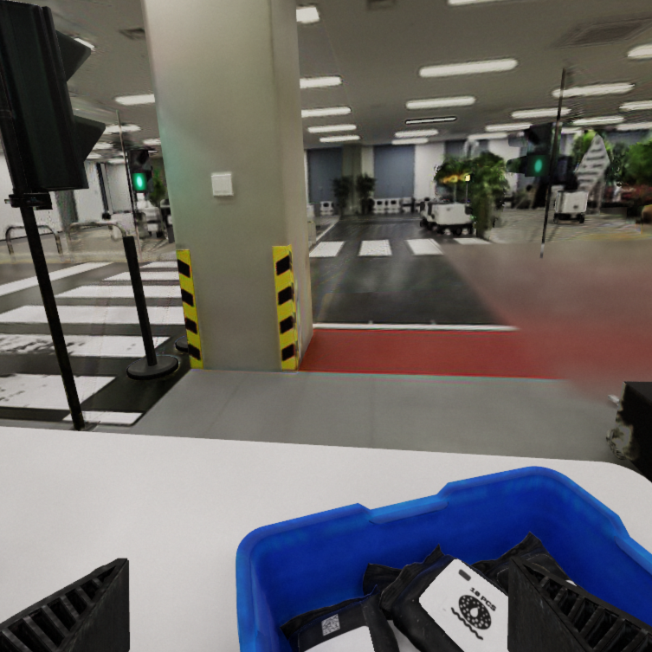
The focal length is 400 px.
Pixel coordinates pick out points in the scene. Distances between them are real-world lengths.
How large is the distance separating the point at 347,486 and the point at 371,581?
15.2cm

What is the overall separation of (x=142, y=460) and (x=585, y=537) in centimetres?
52.6

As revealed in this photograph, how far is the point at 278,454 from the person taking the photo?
57.0 centimetres

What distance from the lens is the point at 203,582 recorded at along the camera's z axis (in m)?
0.39

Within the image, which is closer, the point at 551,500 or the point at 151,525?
the point at 551,500

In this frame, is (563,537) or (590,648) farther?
(563,537)

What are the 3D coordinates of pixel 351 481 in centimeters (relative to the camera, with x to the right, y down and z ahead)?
(2.8, 19.7, 51.6)

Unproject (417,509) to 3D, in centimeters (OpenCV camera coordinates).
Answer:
(8.1, 16.8, 38.0)

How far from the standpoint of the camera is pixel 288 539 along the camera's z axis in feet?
1.14

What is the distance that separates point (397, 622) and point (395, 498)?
0.18 metres

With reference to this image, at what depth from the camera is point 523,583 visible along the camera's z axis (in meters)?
0.11

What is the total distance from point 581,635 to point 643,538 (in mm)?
459

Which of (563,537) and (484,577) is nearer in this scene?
(484,577)

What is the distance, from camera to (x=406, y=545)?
379mm

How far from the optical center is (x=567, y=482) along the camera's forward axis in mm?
397

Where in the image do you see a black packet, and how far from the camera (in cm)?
(331,649), 28.7 cm

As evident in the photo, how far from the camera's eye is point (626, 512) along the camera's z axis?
18.39 inches

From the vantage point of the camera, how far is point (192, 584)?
0.39 metres
